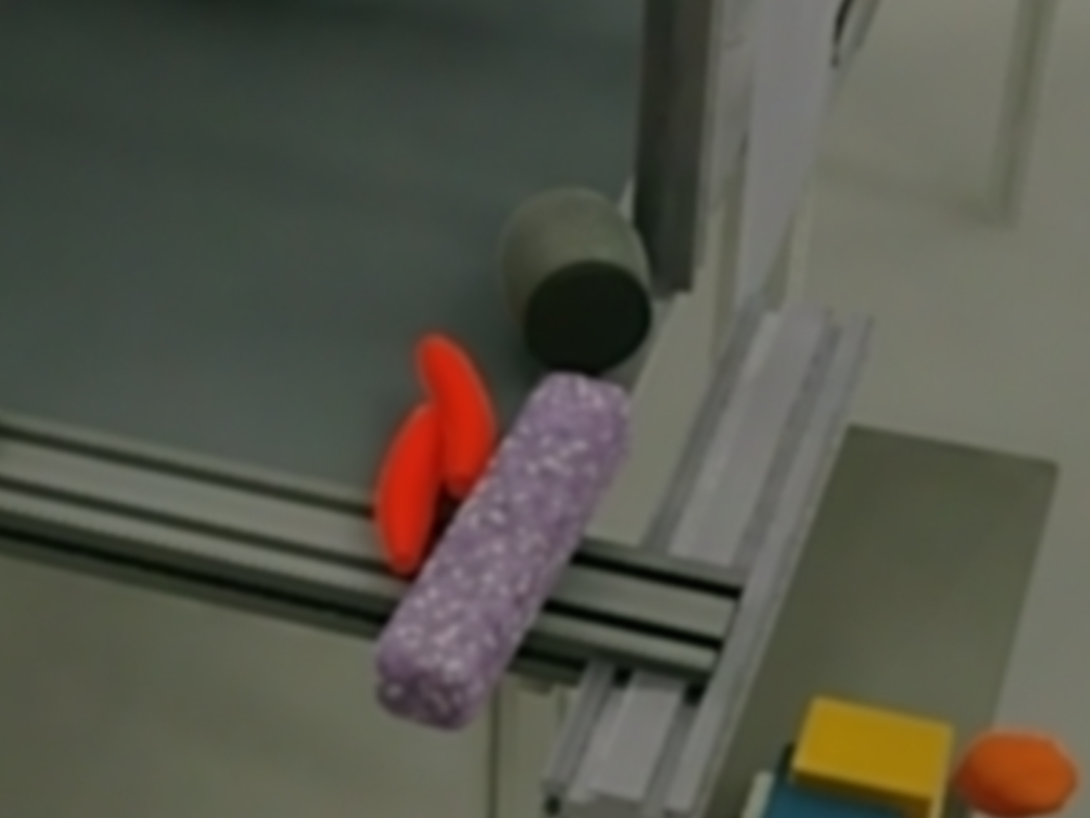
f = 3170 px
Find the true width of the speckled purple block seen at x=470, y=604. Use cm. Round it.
5 centimetres
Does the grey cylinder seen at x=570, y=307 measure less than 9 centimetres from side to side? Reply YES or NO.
YES
